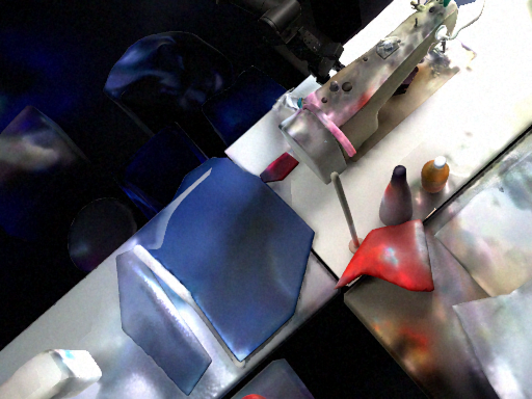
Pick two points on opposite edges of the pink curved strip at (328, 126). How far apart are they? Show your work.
Physical size ≈ 20.0 cm
Opposite edges: (306, 104), (356, 153)
Apparent size = √((356 - 306)² + (153 - 104)²) = 70 px
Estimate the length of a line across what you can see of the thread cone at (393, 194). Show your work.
Physical size ≈ 7.8 cm
Opposite edges: (382, 196), (411, 193)
Apparent size = √((411 - 382)² + (196 - 193)²) = 29 px
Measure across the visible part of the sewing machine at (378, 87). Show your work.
Physical size ≈ 60.0 cm
Opposite edges: (299, 156), (456, 21)
Apparent size = √((456 - 299)² + (156 - 21)²) = 207 px
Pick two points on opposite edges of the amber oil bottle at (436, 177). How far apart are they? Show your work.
Physical size ≈ 7.1 cm
Opposite edges: (420, 173), (446, 180)
Apparent size = √((446 - 420)² + (180 - 173)²) = 27 px
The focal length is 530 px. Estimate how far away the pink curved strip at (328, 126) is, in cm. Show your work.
Distance = focal length × physical size / apparent size = 530 × 20.0 / 70 = 151.4 cm
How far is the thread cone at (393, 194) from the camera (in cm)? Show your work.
Distance = focal length × physical size / apparent size = 530 × 7.8 / 29 = 142.6 cm
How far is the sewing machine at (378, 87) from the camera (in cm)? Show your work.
Distance = focal length × physical size / apparent size = 530 × 60.0 / 207 = 153.6 cm
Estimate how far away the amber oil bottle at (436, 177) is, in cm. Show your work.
Distance = focal length × physical size / apparent size = 530 × 7.1 / 27 = 139.4 cm
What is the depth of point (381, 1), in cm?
242.0
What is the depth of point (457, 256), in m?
1.535
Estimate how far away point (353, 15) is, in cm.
229.8
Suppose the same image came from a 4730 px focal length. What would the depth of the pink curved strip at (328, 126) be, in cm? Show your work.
Distance = focal length × physical size / apparent size = 4730 × 20.0 / 70 = 1351.4 cm
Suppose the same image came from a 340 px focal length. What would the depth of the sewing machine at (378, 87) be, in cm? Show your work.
Distance = focal length × physical size / apparent size = 340 × 60.0 / 207 = 98.6 cm
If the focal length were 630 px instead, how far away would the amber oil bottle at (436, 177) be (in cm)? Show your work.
Distance = focal length × physical size / apparent size = 630 × 7.1 / 27 = 165.7 cm
